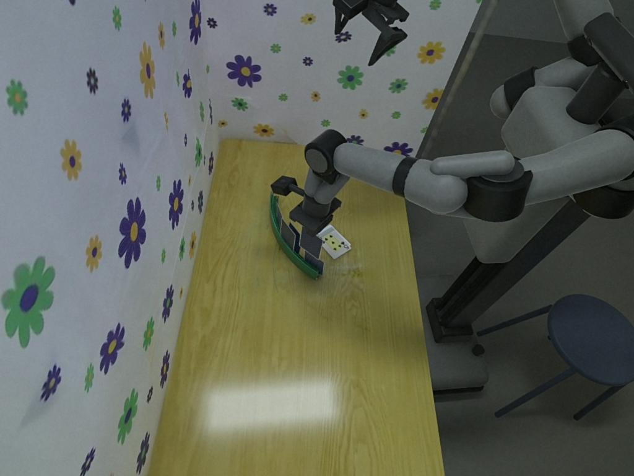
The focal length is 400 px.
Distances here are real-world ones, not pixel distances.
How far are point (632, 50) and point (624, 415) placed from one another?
1683 millimetres

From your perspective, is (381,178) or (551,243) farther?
(551,243)

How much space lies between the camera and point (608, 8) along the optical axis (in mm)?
737

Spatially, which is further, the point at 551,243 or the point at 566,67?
the point at 551,243

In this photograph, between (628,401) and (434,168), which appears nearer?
(434,168)

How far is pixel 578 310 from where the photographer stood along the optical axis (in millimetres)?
1407

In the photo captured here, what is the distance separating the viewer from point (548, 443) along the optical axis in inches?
62.55

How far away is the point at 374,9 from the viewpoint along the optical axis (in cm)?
67.1

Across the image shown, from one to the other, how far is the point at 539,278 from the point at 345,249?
4.617 ft

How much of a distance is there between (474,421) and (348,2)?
1.580m

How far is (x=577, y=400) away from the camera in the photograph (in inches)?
66.90

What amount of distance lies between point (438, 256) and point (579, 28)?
1.371 meters

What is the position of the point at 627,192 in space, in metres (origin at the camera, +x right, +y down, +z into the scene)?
(0.497, -0.073, 0.645)

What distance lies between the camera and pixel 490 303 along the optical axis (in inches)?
52.97

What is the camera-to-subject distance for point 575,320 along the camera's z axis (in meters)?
1.382

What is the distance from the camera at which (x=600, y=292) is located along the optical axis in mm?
2021

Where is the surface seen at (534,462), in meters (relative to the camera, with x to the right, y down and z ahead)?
(0.832, 0.858, 1.545)
